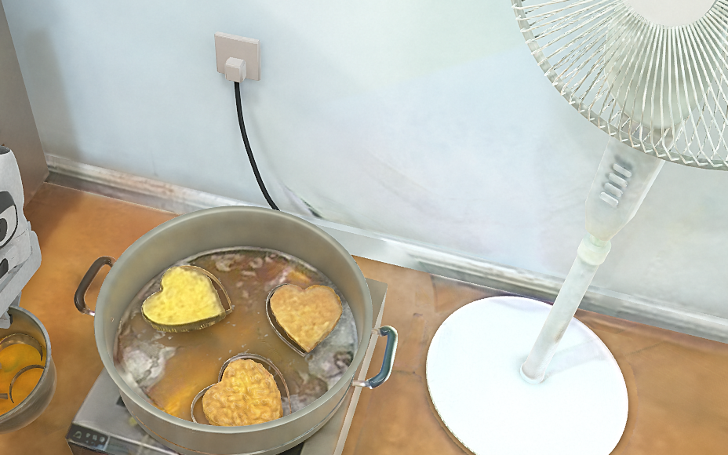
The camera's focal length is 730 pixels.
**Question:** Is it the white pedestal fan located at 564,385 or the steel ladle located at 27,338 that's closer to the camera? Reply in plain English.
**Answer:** Of the white pedestal fan located at 564,385 and the steel ladle located at 27,338, the lower depth value goes to the steel ladle.

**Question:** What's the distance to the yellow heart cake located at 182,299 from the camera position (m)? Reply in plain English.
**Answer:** The camera sees the yellow heart cake located at 182,299 at a depth of 1.220 m.

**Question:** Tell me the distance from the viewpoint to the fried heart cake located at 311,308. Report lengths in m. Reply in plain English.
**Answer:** Looking through the camera, the fried heart cake located at 311,308 is about 1.239 m away.

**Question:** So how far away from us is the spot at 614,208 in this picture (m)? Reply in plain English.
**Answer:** The camera sees the spot at 614,208 at a depth of 1.020 m.

